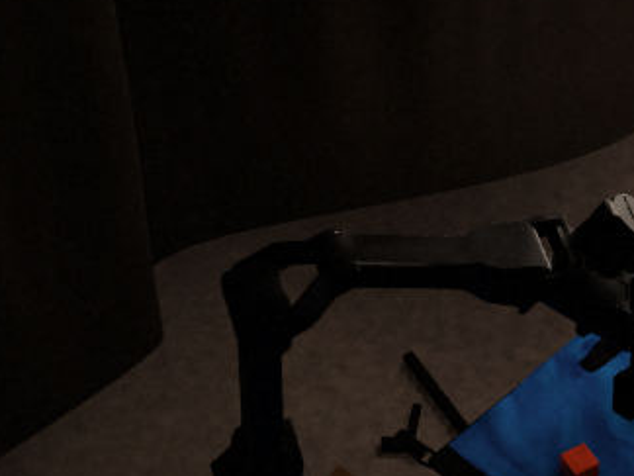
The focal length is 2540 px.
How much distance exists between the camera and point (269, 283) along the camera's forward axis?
233.1 cm

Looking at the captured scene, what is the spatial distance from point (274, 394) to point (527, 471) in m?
0.372

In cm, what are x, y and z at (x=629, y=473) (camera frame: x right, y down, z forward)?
(32.8, 24.6, 266.1)

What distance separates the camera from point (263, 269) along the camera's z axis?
234.1 centimetres

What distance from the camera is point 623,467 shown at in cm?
266.6

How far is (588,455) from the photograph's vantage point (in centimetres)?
264.2

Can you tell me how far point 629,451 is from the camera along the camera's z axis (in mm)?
2678

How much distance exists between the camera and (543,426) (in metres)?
2.708

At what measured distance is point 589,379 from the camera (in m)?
2.744

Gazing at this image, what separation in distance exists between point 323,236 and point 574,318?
0.278 m

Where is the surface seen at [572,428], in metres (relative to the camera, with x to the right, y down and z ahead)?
(0.272, 0.202, 2.704)

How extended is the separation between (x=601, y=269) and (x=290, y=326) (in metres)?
0.308

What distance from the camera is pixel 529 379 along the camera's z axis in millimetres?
2750

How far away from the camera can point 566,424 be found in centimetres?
270.7

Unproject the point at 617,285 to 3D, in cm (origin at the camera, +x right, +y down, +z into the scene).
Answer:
(28.9, 4.5, 244.4)
